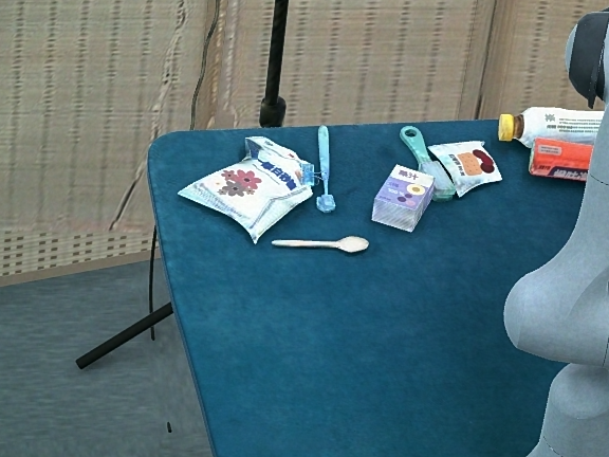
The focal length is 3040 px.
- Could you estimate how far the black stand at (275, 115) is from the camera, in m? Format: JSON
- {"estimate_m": 4.96}
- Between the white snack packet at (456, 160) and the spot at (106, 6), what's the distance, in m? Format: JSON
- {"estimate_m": 0.75}
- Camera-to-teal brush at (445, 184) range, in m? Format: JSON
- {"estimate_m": 4.42}
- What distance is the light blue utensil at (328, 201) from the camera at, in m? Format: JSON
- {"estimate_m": 4.38}
